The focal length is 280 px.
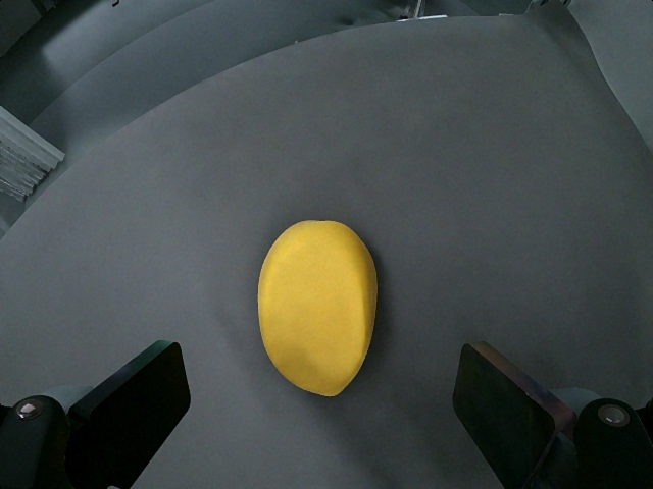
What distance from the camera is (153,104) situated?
1.083 m

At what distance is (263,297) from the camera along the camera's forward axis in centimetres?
11.6

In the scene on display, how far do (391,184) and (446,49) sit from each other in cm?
17.0

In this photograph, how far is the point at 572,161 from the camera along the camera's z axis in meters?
0.176

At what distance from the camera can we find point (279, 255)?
0.383ft

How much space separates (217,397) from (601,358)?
0.923 ft

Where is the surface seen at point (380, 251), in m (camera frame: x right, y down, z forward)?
(0.030, 0.004, 0.156)

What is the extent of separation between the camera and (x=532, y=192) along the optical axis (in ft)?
0.547

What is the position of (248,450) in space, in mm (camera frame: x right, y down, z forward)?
(-45, 119, 127)

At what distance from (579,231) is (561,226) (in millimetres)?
23

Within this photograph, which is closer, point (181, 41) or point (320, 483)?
point (320, 483)

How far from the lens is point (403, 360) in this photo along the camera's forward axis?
0.141 m

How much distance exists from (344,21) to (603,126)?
1528mm

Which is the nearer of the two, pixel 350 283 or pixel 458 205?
pixel 350 283

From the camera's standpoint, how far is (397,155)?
172mm

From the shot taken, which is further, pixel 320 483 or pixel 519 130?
pixel 519 130

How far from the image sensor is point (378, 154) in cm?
17.2
